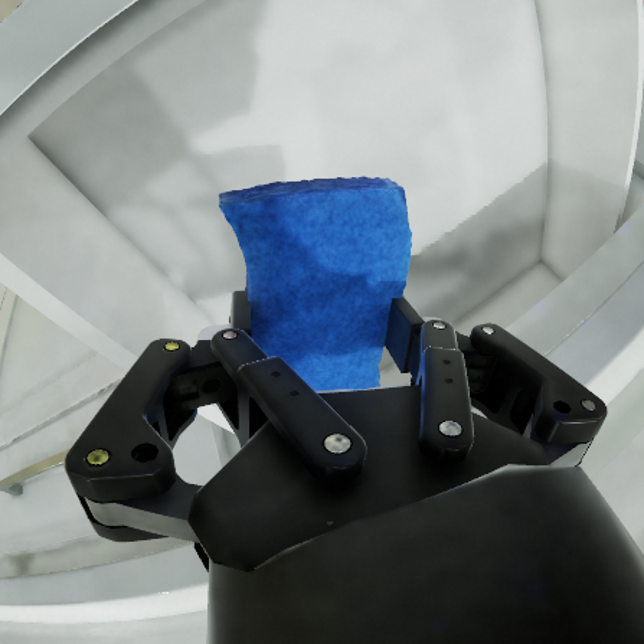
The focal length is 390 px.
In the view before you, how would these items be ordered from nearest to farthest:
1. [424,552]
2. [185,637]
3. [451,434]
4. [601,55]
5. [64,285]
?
1. [424,552]
2. [451,434]
3. [64,285]
4. [601,55]
5. [185,637]

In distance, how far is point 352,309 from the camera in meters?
0.157

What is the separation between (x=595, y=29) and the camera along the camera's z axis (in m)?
0.193

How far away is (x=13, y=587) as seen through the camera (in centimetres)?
25.4

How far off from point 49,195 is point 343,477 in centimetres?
20.0

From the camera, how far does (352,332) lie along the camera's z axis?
16.2cm

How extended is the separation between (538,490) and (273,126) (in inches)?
9.58

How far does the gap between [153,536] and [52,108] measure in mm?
127

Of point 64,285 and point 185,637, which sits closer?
point 64,285

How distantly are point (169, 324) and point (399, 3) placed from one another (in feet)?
0.883

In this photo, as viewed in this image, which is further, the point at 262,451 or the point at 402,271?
the point at 402,271

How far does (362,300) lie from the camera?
15.5cm

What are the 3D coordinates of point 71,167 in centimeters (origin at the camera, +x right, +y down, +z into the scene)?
(-15.1, -9.3, 18.6)

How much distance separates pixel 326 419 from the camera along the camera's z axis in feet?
0.267

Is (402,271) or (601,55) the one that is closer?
(402,271)

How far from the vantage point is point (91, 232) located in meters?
0.193

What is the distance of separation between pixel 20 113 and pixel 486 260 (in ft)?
1.544

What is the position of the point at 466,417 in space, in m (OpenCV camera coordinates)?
(0.033, 0.022, 0.083)

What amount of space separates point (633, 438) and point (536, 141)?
0.709m

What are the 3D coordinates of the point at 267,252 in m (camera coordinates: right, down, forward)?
(-0.020, -0.025, 0.140)

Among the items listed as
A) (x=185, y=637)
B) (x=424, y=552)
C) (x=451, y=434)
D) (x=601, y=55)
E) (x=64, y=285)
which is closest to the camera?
(x=424, y=552)

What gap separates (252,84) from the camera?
7.90 inches

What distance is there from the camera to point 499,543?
3.5cm
